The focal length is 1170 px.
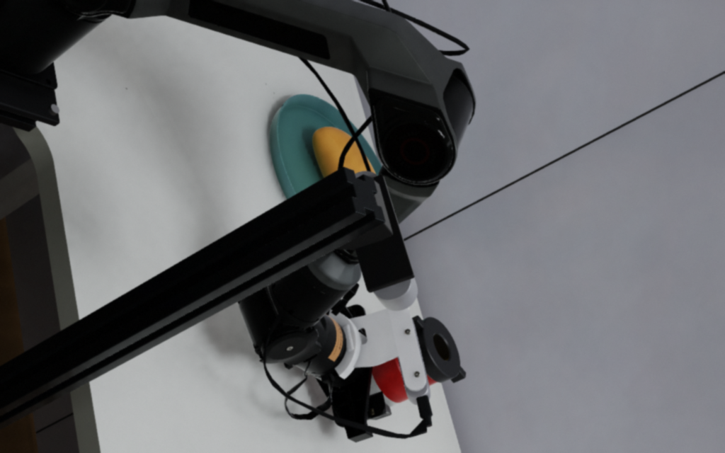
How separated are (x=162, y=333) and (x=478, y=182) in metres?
0.769

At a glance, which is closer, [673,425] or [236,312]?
[236,312]

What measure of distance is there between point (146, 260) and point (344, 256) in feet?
0.701

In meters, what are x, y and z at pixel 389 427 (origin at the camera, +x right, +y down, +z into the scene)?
(0.029, 0.223, 1.300)

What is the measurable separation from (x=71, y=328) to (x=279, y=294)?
0.867 feet

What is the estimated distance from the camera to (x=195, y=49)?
4.325 feet

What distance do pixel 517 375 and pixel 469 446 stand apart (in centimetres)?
10.6

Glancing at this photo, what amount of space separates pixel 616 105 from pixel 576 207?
0.421ft

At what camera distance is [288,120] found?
1.410 meters

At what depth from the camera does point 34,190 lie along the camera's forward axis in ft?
5.964

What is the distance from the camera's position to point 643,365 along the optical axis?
1.299 meters

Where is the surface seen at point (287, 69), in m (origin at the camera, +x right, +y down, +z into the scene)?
(-0.094, -0.197, 1.470)

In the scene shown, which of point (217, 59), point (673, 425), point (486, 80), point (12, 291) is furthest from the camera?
point (12, 291)

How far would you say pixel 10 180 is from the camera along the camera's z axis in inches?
71.70

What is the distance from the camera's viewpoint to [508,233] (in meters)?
1.430

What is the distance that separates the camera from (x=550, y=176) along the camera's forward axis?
4.627ft

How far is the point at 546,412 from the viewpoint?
1357 mm

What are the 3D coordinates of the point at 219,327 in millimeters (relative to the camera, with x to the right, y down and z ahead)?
(-139, 98, 1137)

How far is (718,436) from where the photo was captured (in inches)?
48.65

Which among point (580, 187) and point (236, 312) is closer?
point (236, 312)

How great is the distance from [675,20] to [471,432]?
541mm

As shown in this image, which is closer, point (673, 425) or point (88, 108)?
point (88, 108)

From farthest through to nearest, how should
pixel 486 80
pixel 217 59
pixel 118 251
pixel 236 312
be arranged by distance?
1. pixel 486 80
2. pixel 217 59
3. pixel 236 312
4. pixel 118 251
